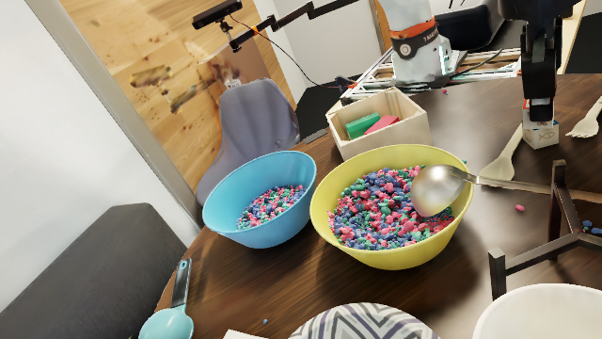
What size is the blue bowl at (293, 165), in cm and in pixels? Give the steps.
Physical span ≈ 16.1 cm
Opposite edges: (211, 229), (315, 177)
Span in the image = √((315 − 211)² + (229 − 177)²) = 116 px
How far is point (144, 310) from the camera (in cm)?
134.3
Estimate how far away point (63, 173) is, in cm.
141.5
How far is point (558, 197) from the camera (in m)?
0.245
